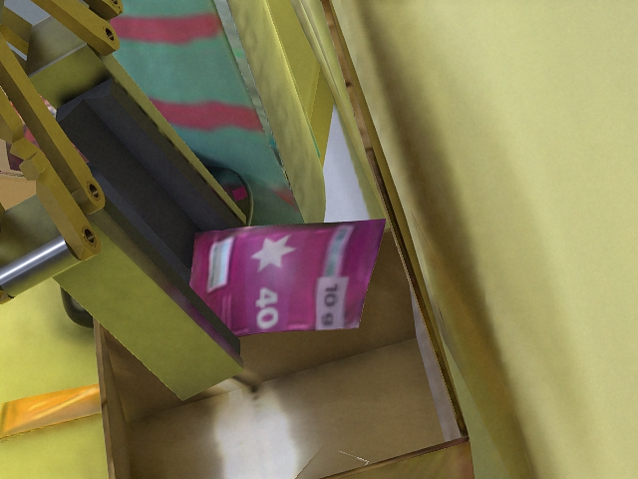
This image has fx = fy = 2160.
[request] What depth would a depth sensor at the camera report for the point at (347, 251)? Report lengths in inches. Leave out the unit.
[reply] 25.1
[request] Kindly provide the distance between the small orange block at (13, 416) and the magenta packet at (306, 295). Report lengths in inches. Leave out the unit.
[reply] 6.4
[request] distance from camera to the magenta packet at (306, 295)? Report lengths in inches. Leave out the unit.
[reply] 24.7
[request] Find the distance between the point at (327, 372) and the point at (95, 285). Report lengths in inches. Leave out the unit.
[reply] 6.0
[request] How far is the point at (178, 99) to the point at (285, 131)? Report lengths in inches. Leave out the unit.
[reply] 1.8
